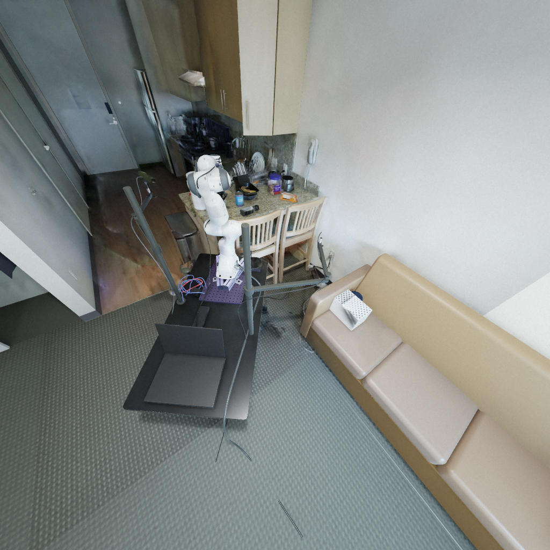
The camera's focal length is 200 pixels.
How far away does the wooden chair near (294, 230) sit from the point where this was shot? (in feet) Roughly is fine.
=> 7
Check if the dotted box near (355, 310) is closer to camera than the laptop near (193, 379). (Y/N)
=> N
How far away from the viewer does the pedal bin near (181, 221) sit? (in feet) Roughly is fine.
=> 7
